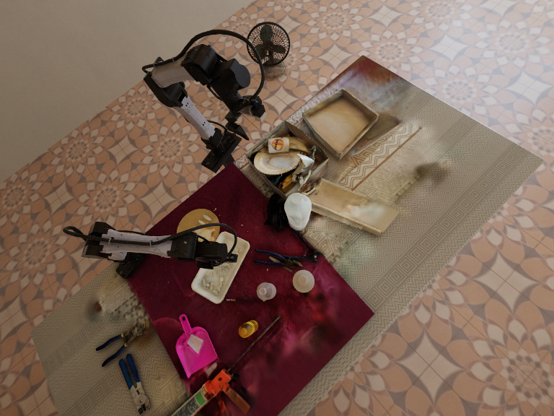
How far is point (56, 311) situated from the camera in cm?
101.3

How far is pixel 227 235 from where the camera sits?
3.282 feet

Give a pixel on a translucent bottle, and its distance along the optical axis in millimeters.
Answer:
(297,285), 744 millimeters

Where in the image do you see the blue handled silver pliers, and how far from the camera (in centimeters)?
(126, 375), 88.2 centimeters

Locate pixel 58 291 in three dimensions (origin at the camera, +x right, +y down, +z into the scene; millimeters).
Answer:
(-1822, 696, 1909)

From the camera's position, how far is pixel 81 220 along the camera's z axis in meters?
2.109

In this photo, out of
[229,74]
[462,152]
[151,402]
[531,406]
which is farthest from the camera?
[531,406]

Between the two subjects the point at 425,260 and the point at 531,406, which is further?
the point at 531,406

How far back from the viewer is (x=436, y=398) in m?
1.357

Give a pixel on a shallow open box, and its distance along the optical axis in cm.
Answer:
[331, 126], 112.7 cm

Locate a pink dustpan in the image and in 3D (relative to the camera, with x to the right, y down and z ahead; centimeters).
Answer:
(188,365), at (-33.5, 59.5, 86.7)

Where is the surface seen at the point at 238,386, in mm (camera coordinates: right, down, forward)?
(-139, 642, 826)

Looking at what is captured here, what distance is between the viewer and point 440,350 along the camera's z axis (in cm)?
142.9

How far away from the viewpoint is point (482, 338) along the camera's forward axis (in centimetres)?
142.0

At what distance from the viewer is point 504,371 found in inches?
53.33

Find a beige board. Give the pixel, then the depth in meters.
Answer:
(364, 214), 0.903 meters

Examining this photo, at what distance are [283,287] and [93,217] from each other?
2.096 meters

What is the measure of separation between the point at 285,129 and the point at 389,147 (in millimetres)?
491

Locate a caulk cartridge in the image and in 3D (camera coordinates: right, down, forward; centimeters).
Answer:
(190, 404), at (-29.6, 67.3, 78.6)

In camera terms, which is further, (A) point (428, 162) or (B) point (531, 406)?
(B) point (531, 406)

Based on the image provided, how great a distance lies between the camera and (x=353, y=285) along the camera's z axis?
884mm

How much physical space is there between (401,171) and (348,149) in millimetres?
250

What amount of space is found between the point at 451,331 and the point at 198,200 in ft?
5.695
